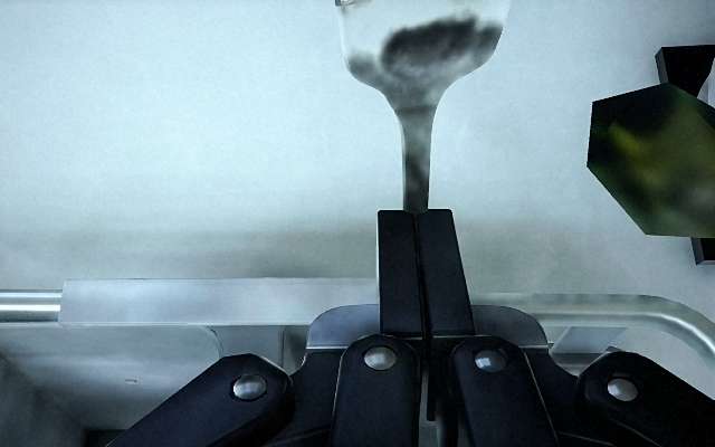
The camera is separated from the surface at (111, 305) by 0.20 m.
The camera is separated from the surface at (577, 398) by 0.10 m.
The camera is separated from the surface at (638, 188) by 0.18 m.
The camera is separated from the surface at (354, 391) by 0.10 m.
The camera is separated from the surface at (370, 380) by 0.10 m.
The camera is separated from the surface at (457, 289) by 0.13 m.
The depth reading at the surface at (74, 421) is 0.26 m.
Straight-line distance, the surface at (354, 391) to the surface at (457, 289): 0.03 m.
